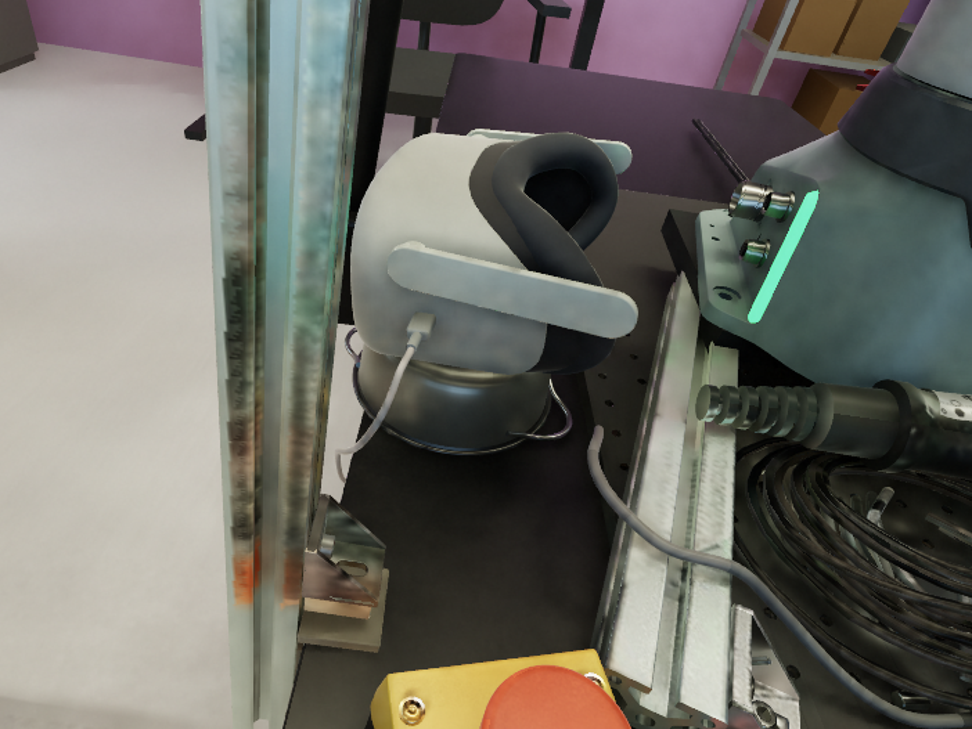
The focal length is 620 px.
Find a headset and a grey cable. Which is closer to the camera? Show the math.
Headset: pixel (457, 219), depth ≈ 27.4 cm
Grey cable: pixel (662, 542), depth ≈ 23.8 cm
Depths: 23.8 < 27.4
Answer: grey cable
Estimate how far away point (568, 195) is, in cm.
39.3
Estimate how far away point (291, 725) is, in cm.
22.8
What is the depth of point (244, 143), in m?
0.136
